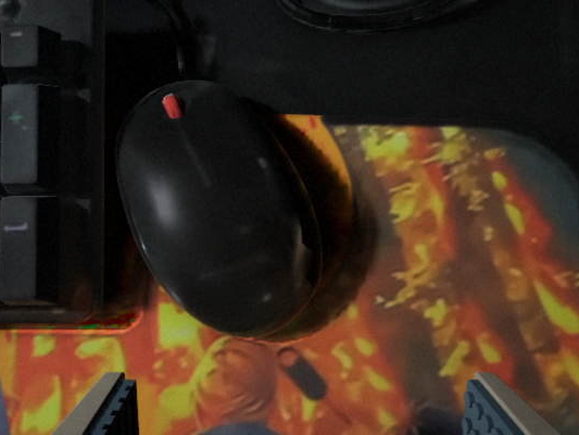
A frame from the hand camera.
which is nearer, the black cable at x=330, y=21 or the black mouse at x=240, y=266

The black mouse.

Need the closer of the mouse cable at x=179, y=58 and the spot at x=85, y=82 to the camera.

The spot at x=85, y=82.

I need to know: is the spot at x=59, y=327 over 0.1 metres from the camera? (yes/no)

Yes.

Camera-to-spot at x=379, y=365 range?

0.164 metres.

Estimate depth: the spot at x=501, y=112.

0.193 metres.

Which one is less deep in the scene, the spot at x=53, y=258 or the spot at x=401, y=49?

The spot at x=53, y=258.

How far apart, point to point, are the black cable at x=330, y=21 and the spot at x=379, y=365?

0.143 metres.

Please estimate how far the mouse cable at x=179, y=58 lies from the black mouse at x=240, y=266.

0.099 metres.

